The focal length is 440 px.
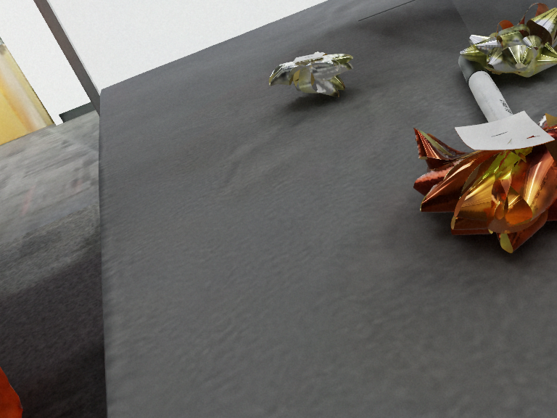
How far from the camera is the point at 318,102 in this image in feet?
1.075

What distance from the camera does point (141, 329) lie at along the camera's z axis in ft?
0.564

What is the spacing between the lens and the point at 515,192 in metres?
0.132

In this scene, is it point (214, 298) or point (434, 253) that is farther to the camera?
point (214, 298)

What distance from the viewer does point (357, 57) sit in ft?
1.303

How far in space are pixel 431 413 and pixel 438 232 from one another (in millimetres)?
72

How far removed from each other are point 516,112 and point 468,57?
0.205 ft

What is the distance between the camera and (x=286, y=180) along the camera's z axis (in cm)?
23.7

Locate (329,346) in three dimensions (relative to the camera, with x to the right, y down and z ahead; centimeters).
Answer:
(1.6, 4.2, 13.4)

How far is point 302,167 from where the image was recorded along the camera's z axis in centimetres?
24.4

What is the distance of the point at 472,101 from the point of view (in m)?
0.244

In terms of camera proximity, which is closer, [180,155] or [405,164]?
[405,164]

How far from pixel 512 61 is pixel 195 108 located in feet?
0.931

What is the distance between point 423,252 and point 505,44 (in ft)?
0.510

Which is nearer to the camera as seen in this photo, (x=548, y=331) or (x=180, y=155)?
(x=548, y=331)

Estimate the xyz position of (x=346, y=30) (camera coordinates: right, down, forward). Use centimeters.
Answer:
(7.9, -20.7, 51.0)

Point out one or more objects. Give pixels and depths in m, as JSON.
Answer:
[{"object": "gold gift bow", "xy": [516, 45], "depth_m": 0.238}, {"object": "white marker", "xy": [481, 80], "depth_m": 0.233}, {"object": "copper-orange gift bow", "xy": [502, 184], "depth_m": 0.132}]

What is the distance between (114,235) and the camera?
0.817 ft
